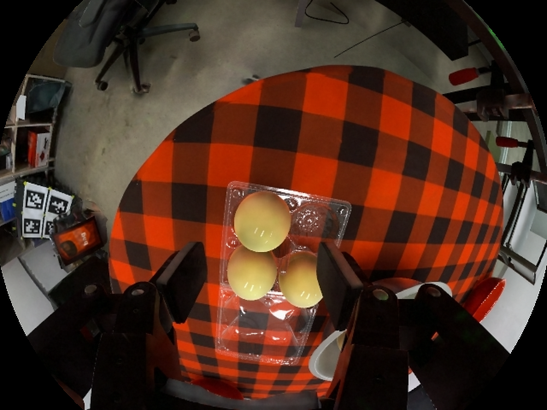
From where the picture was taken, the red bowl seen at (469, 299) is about 9.3 in away.
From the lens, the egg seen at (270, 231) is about 4.8 in away.
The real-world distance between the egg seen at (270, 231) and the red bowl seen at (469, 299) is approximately 20.0 in.
